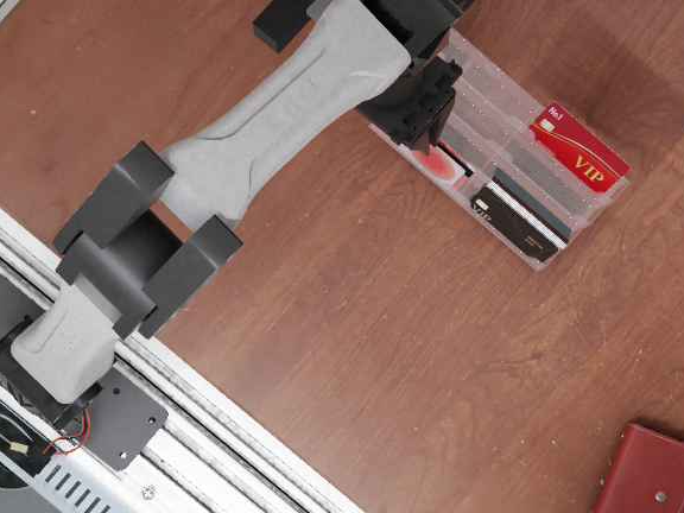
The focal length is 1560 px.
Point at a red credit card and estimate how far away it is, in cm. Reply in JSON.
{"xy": [596, 159], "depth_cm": 130.2}
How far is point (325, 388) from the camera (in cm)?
138.7
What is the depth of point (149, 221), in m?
1.022
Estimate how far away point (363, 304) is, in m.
1.388
